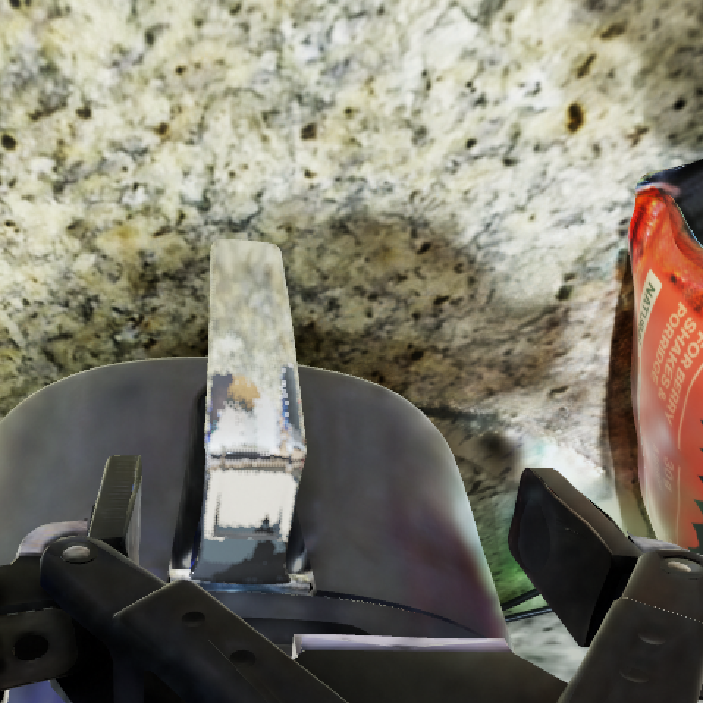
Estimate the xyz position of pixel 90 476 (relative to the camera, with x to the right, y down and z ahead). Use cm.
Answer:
(-10.7, 5.2, 25.6)

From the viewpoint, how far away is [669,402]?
335 mm

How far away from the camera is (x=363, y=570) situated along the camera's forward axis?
0.797ft

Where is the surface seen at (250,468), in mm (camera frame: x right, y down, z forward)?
(-32, 37, 198)

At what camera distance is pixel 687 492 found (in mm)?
354

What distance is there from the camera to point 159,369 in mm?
302

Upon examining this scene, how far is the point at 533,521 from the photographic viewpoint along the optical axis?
15.7 centimetres

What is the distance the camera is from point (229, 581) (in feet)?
0.72

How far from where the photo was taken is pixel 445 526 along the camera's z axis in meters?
0.29

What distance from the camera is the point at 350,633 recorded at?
218 mm

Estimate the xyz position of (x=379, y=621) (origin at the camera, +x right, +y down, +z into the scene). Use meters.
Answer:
(0.007, 0.093, 0.226)

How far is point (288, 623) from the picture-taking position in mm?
213

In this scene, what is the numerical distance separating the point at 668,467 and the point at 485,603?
13.5cm
